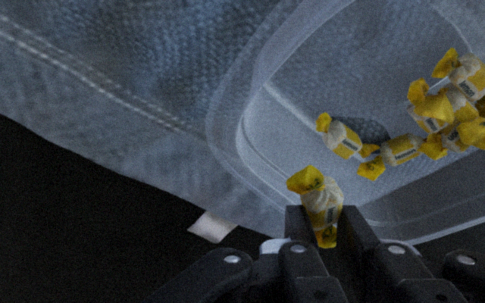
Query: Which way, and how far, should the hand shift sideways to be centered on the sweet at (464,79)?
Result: right: 8.0 cm
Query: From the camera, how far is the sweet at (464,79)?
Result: around 20.0 cm
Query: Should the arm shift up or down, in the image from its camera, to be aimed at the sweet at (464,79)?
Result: up
